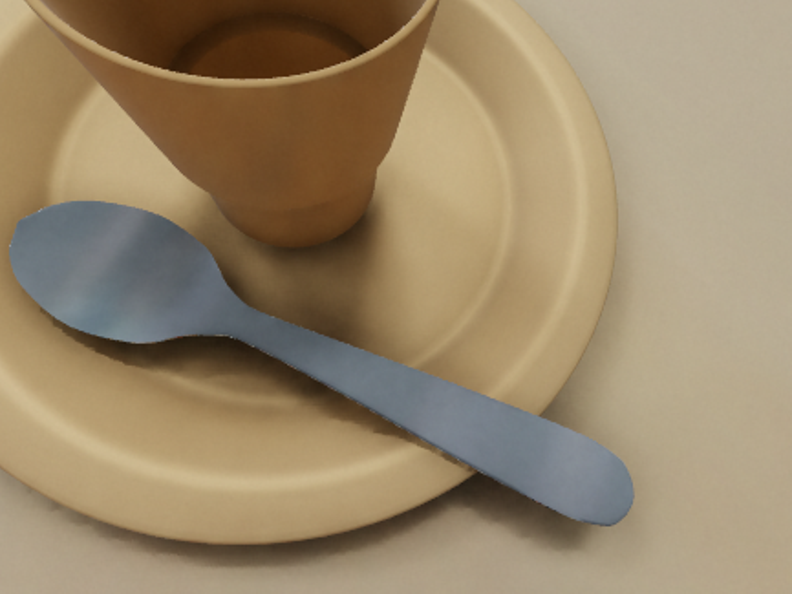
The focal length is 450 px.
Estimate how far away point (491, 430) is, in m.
0.091
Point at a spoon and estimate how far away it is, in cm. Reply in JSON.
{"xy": [138, 291], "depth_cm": 10.0}
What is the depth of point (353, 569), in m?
0.096
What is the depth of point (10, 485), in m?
0.091
